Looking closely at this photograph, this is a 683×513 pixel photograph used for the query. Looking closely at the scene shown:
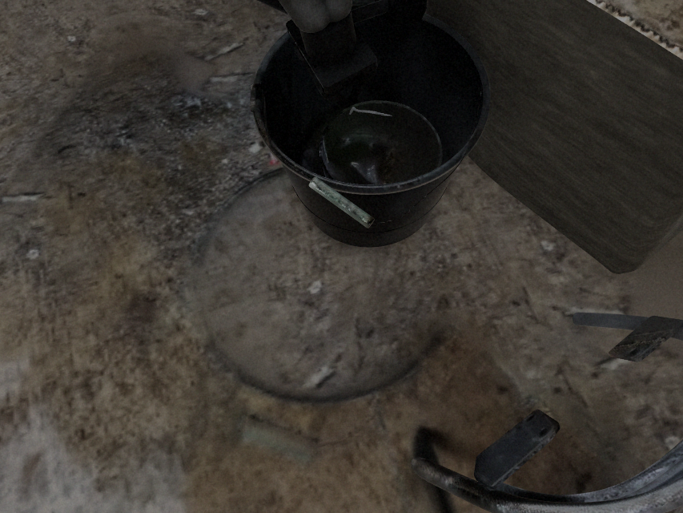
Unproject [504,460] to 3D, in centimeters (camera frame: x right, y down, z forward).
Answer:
(17.0, 21.3, 68.0)

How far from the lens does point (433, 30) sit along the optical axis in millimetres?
853

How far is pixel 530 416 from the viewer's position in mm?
718

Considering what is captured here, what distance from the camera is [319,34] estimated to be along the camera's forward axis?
0.655 metres

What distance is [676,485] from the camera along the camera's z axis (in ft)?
1.735

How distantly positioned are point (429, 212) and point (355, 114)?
18.0cm

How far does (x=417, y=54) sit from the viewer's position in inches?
35.33

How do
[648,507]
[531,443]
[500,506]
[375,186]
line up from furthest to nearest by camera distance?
1. [375,186]
2. [531,443]
3. [500,506]
4. [648,507]

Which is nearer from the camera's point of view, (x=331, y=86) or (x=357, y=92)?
(x=331, y=86)

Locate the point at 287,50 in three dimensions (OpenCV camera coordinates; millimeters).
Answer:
(-72, -271, 854)

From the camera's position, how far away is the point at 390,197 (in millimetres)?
770

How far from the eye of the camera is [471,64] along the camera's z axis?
824 mm

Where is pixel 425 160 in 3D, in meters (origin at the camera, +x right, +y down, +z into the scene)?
(0.120, -0.137, 0.928)

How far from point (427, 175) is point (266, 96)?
245 mm

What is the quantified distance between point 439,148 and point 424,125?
0.053 m

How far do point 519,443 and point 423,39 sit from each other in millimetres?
530

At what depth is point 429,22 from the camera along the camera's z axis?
850 millimetres

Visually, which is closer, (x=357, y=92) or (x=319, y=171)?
(x=357, y=92)

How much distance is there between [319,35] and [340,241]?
35.6 cm

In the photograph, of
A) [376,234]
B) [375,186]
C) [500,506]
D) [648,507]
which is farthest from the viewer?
[376,234]

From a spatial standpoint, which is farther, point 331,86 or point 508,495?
point 331,86

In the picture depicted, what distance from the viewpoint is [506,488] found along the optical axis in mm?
659

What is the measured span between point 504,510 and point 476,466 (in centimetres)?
7.6
